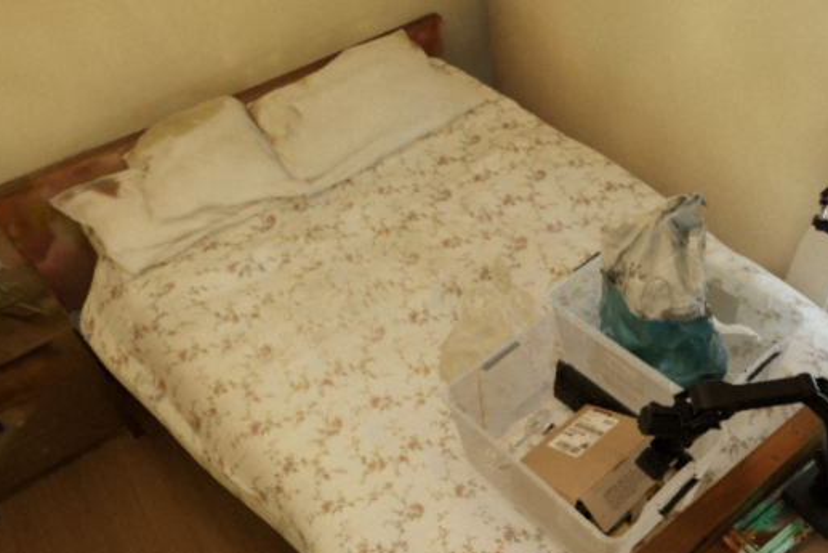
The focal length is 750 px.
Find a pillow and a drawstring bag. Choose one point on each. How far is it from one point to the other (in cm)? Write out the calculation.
Pillow: at (373, 114), depth ≈ 261.9 cm
Drawstring bag: at (659, 250), depth ≈ 181.1 cm
Offset across the image ≈ 103.0 cm
Depth offset = 261.9 - 181.1 = 80.8 cm
Total distance = sqrt(offset across the image^2 + depth offset^2) = sqrt(103.0^2 + 80.8^2) = 130.9 cm
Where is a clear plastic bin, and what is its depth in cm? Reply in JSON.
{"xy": [482, 422], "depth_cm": 185.1}
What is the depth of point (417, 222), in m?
2.46
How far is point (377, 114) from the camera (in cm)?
262.5
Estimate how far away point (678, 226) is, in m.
1.84
